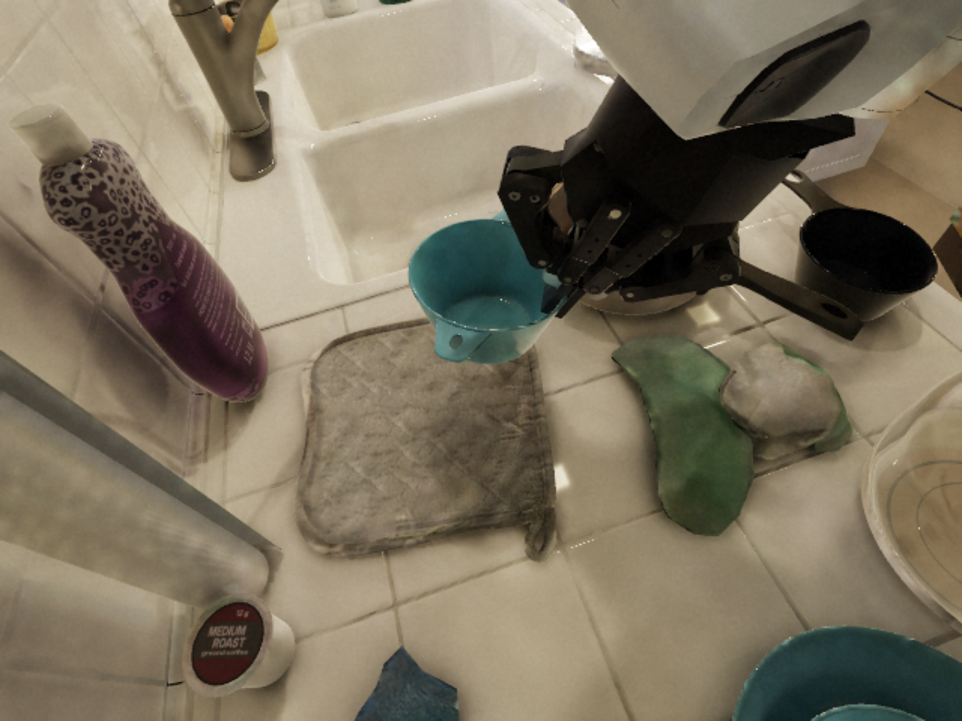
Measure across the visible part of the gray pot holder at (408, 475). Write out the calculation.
Real size ≈ 18.9 cm
Opposite edges: (306, 435), (549, 442)
Size in pixels = √((549 - 306)² + (442 - 435)²) = 243 px
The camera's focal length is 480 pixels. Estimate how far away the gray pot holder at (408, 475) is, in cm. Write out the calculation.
Distance from the camera = focal length × real size / size in pixels = 480 × 18.9 / 243 = 37.3 cm
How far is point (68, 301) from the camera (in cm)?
30.6
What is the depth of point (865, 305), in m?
0.366
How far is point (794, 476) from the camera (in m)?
0.323
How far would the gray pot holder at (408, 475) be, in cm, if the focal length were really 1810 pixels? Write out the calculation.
Distance from the camera = focal length × real size / size in pixels = 1810 × 18.9 / 243 = 140.8 cm
